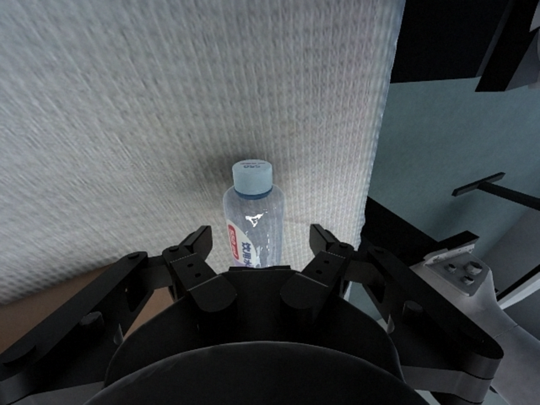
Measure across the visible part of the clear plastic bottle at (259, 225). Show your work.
Physical size ≈ 5.1 cm
Opposite edges: (227, 227), (283, 225)
Apparent size = sqrt((283 - 227)^2 + (227 - 225)^2) = 56 px
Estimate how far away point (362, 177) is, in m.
0.213
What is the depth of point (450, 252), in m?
0.381
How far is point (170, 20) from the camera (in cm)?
10.1
